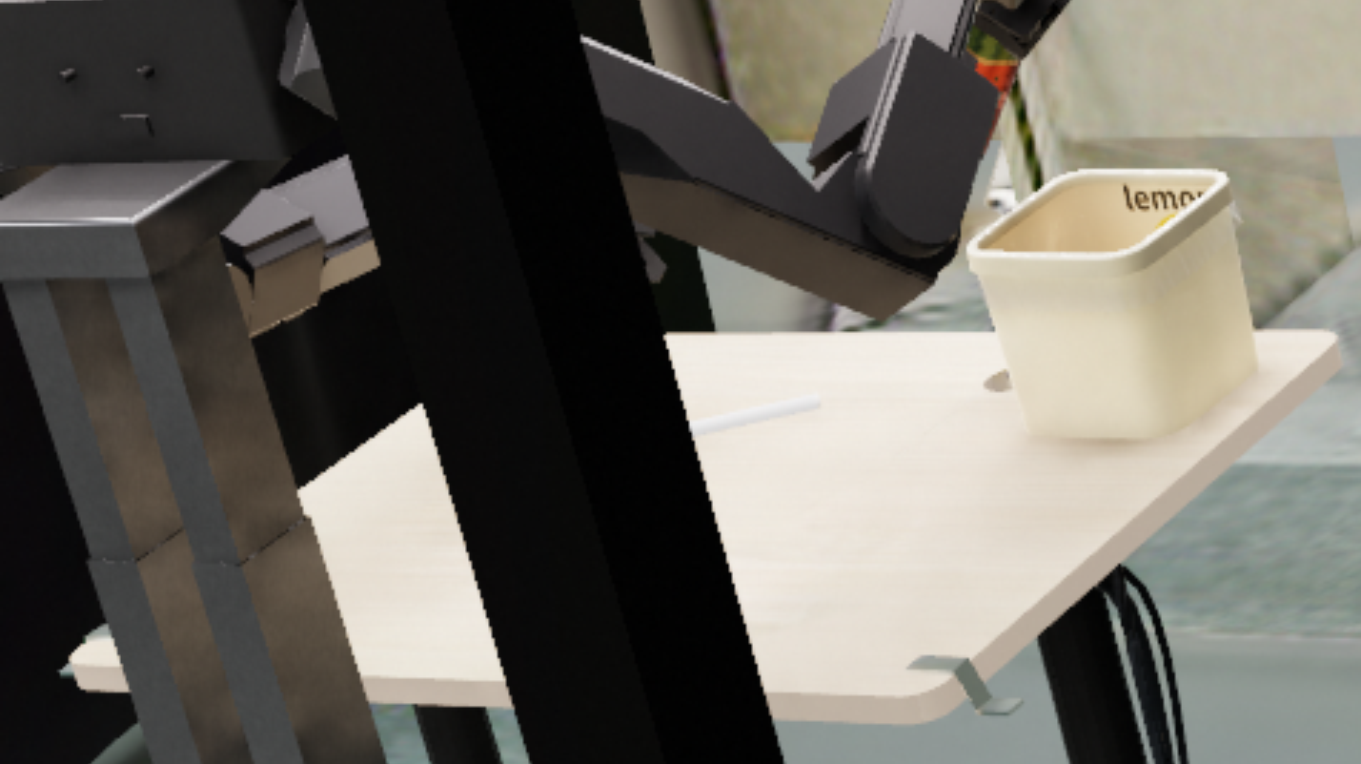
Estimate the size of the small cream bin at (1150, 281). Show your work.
True size ≈ 18.8 cm
Edge pixels: (992, 320), (1243, 287)
Size in pixels = √((1243 − 992)² + (320 − 287)²) = 253 px
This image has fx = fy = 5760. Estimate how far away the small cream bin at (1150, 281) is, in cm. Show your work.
Depth = focal length × true size ÷ size in pixels = 5760 × 18.8 ÷ 253 = 428.0 cm
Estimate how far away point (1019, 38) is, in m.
4.141
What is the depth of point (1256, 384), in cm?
425.0
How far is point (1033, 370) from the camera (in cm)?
423.4
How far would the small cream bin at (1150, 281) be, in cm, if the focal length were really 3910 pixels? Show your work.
Depth = focal length × true size ÷ size in pixels = 3910 × 18.8 ÷ 253 = 290.5 cm
